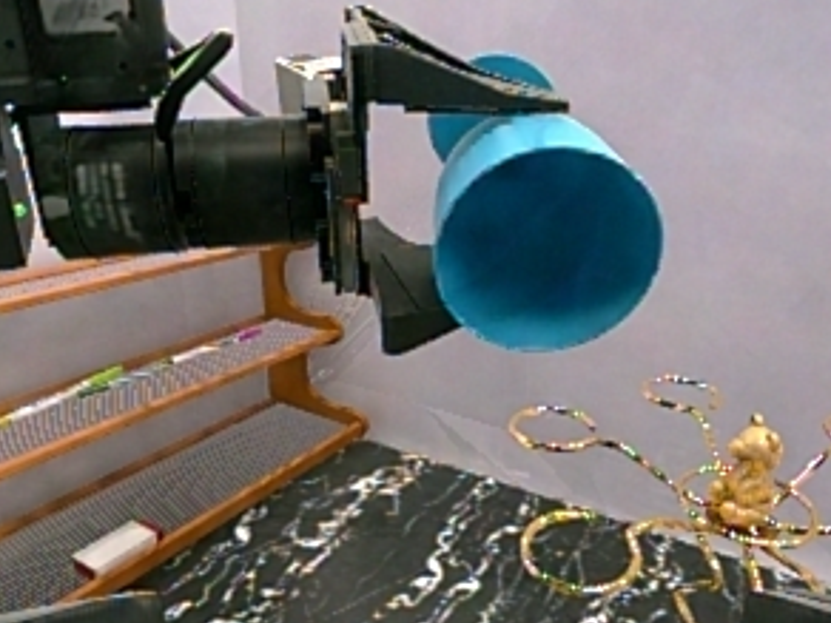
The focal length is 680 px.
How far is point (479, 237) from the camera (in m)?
0.32
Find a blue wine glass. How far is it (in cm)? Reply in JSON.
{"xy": [559, 265], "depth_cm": 30.6}
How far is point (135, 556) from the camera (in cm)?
67.7
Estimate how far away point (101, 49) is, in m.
0.25
